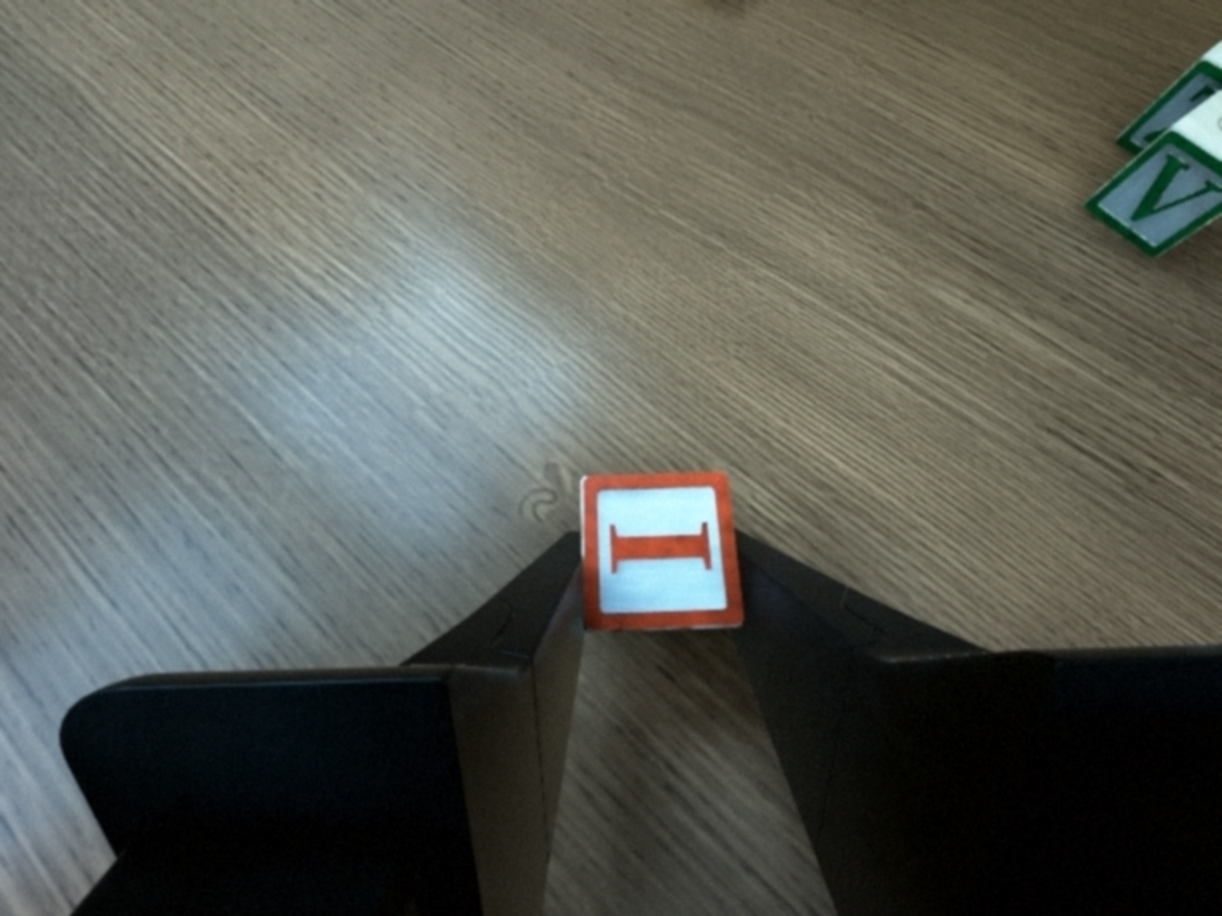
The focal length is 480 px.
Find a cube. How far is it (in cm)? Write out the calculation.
Location: (648, 554)
Opposite edges: (657, 473), (663, 629)
Size in the image = √((663 - 657)² + (629 - 473)²) = 156 px
True size ≈ 2.9 cm
Depth = focal length · true size / size in the image = 480 · 2.9 / 156 = 8.9 cm
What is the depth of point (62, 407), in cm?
14.4
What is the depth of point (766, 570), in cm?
8.2
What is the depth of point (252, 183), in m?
0.173
